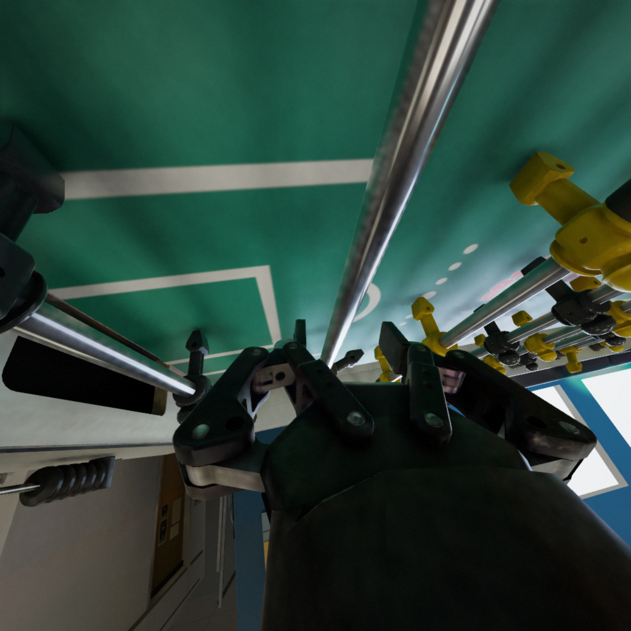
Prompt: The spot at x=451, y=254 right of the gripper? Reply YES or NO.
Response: YES.

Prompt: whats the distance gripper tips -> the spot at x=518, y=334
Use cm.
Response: 31.6 centimeters.

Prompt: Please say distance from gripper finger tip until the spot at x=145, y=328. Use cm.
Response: 23.0 centimeters.

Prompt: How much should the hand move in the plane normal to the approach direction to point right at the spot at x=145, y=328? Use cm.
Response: Left 21.0 centimeters, down 3.7 centimeters.

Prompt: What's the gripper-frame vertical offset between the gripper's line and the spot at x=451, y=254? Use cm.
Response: Up 4.2 centimeters.

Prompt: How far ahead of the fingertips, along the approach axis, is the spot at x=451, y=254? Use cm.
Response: 9.7 centimeters.

